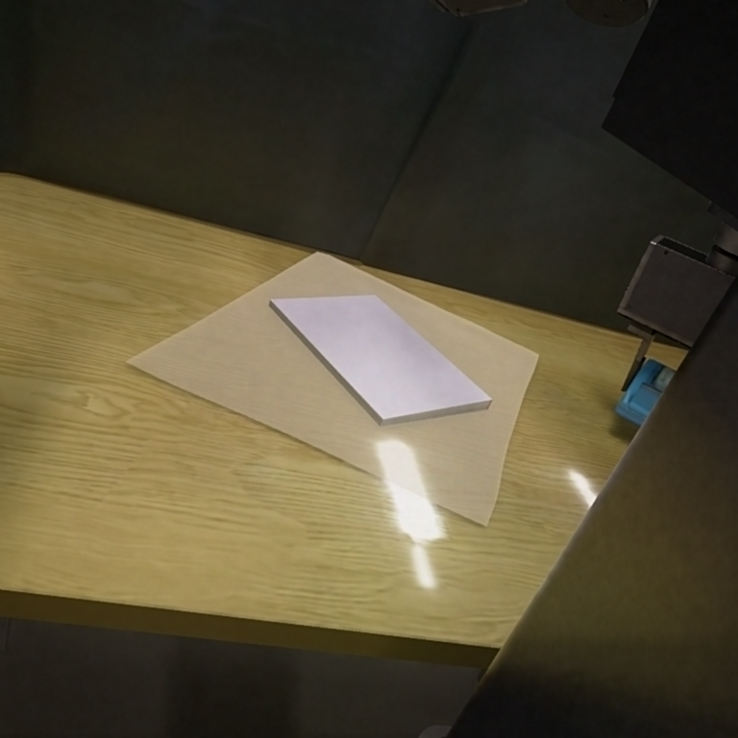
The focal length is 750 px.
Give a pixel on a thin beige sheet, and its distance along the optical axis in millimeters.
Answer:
(251, 374), 678 millimeters

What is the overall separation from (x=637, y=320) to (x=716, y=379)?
0.560 meters

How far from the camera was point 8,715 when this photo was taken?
1095mm

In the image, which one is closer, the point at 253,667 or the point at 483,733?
the point at 483,733

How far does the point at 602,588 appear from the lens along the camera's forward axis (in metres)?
0.302

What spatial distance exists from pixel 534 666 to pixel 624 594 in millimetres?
70

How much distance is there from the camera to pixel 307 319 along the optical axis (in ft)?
2.571

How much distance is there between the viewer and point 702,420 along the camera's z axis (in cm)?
26.9

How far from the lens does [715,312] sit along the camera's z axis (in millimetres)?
276

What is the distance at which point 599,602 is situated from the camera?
0.993 ft

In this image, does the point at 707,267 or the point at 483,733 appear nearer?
the point at 483,733

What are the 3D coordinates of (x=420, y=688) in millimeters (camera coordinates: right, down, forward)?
(94, 587, 1379)

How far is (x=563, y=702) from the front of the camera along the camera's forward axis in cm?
31.1

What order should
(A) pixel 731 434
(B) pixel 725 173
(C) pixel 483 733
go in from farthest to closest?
(C) pixel 483 733, (A) pixel 731 434, (B) pixel 725 173

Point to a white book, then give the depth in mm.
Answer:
[398,394], 712 mm

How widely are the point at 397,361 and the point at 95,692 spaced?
0.793 meters

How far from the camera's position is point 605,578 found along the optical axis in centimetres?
30.2

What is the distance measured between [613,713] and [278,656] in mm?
1149

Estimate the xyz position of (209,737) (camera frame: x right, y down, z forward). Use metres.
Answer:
(-0.247, 0.573, 1.168)
